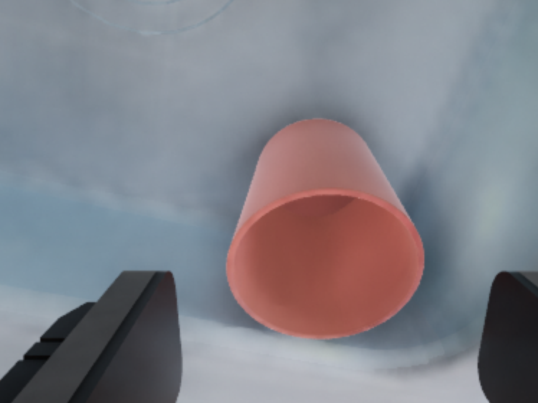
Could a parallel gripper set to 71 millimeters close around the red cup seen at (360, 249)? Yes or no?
yes

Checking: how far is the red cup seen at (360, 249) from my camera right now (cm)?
approximately 13.3 centimeters

